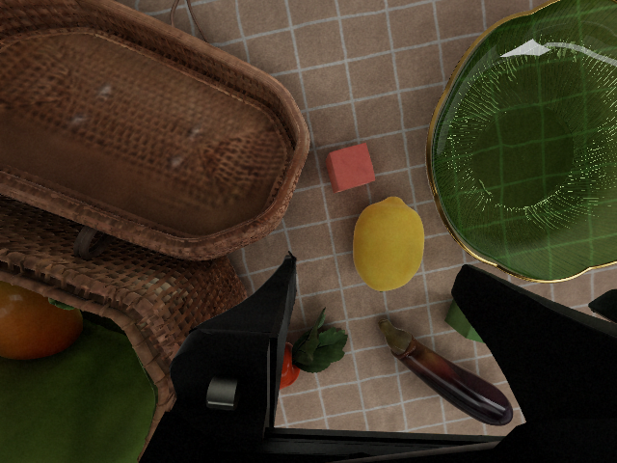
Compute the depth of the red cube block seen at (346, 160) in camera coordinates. 19.4cm.
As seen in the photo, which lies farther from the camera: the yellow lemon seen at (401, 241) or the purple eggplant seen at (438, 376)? The purple eggplant, I'd say.
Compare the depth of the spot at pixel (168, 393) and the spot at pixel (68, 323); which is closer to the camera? The spot at pixel (168, 393) is nearer the lens.
